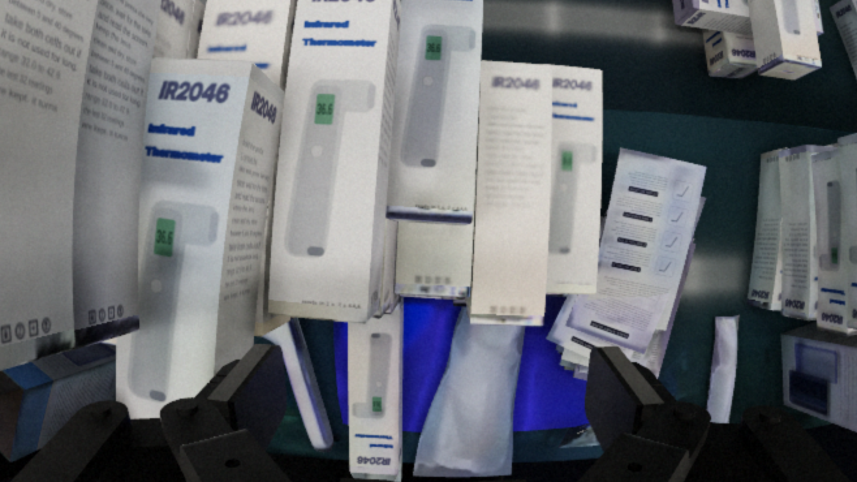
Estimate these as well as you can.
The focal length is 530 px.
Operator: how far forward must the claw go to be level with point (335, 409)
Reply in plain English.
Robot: The forward distance from the fingertips along the tool axis to point (335, 409) is 342 mm.
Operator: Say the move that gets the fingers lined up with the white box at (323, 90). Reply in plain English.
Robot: For the TCP to aim directly at the white box at (323, 90), the required in-plane correction is 53 mm left and 89 mm up.
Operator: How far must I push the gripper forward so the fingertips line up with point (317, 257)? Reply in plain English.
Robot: Measured along the approach axis, the fingertips are short of point (317, 257) by 92 mm.
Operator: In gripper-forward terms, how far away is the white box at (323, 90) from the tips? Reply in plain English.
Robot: In the gripper's forward direction, the gap from the tips to the white box at (323, 90) measures 107 mm.
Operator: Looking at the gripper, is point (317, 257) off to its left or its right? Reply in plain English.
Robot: Relative to the gripper, point (317, 257) is on the left.
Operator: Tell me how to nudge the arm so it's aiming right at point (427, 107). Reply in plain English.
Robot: For a straight-on approach to point (427, 107), shift the end effector 6 mm left and 83 mm up.
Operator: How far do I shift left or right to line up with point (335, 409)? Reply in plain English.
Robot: Taken left-right from the claw, point (335, 409) is located 105 mm left.
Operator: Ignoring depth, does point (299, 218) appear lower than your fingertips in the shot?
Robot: No.
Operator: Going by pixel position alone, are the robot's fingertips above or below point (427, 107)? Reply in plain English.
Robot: In the image, the robot's fingertips are below point (427, 107).
